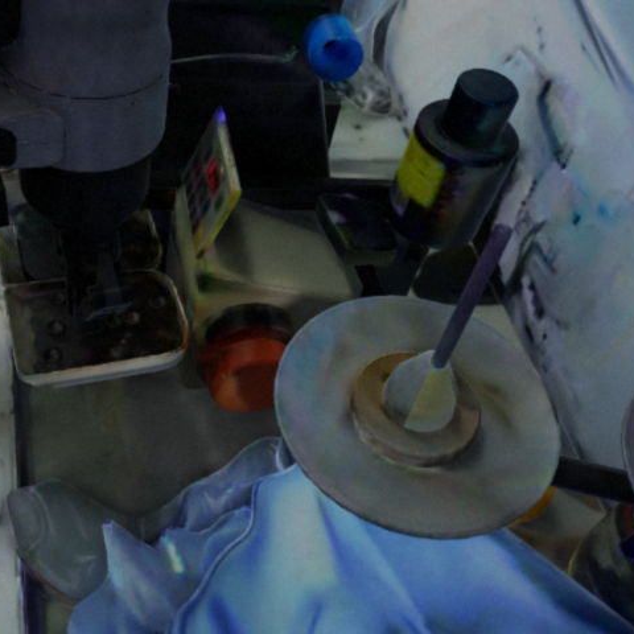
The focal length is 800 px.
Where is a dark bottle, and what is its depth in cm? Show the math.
Position in the image: (429, 206)
Endpoints: (413, 242), (498, 72)
Size in the image = √((498 - 413)² + (242 - 72)²) = 190 px
Physical size ≈ 13.4 cm
Distance from the camera = focal length · physical size / size in the image = 800 · 13.4 / 190 = 56.4 cm
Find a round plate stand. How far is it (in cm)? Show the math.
Position in the image: (425, 466)
Endpoints: (466, 284), (470, 537)
Size in the image = √((470 - 466)² + (537 - 284)²) = 253 px
Physical size ≈ 10.6 cm
Distance from the camera = focal length · physical size / size in the image = 800 · 10.6 / 253 = 33.5 cm
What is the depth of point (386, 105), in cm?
99.0
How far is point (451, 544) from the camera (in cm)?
46.9
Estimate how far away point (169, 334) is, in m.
0.594
